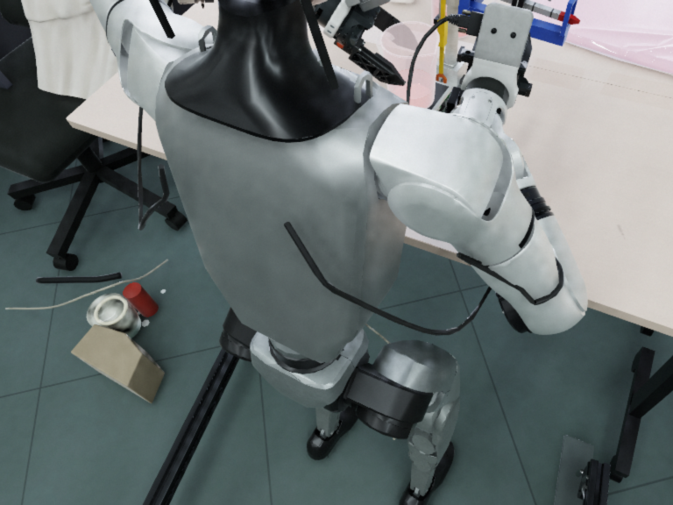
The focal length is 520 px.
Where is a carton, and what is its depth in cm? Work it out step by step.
Position in the image: (118, 350)
Edges: (85, 335), (160, 384)
Size in the image = √((160 − 85)² + (384 − 335)²) = 90 px
Physical size ≈ 22.8 cm
Distance = focal length × physical size ÷ size in the image = 520 × 22.8 ÷ 90 = 131.7 cm
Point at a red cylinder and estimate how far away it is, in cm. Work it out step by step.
Position in the image: (138, 296)
Edges: (127, 285), (154, 314)
Size in the image = √((154 − 127)² + (314 − 285)²) = 40 px
Physical size ≈ 11.9 cm
Distance = focal length × physical size ÷ size in the image = 520 × 11.9 ÷ 40 = 154.7 cm
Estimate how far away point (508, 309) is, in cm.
49.3
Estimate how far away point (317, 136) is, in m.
0.349
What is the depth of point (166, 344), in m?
1.478
